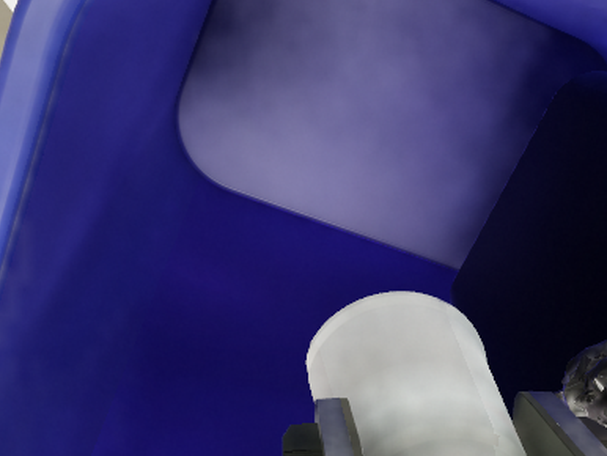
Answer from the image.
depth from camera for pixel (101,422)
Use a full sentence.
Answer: In this image, the depth of pixel (101,422) is roughly 33.7 centimeters.
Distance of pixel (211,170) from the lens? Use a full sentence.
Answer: The distance from the camera to pixel (211,170) comes out to 59.4 centimeters.
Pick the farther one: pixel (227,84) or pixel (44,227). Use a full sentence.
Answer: From the camera's viewpoint, the farther of pixel (227,84) and pixel (44,227) is pixel (227,84).
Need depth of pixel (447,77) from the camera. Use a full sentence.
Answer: The camera is separated from pixel (447,77) by 57.5 centimeters.
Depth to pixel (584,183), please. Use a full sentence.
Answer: The image puts pixel (584,183) at a depth of 39.0 centimeters.
